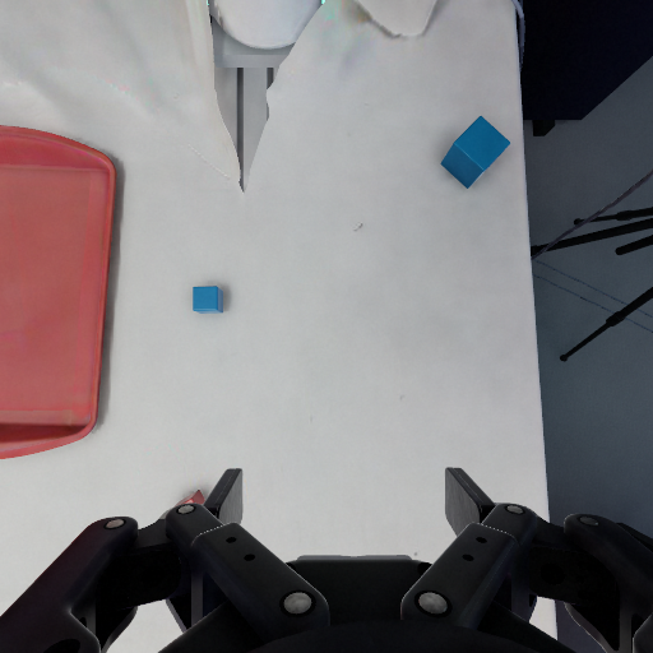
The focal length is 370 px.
Q: Depth reading at the small blue block at pixel <211, 296> in metres? Answer in JSON.
A: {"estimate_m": 0.436}
Q: What distance is point <365, 527> from the camera at in metres? Answer in JSON.
A: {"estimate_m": 0.448}
Q: Measure point <413, 183> to the small blue block at pixel <211, 296>, straight line. Give it in metres. Answer in JSON.
A: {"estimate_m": 0.298}
Q: What's the z-distance of point <184, 46> from the camera in metres? Answer in JSON.
A: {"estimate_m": 0.488}
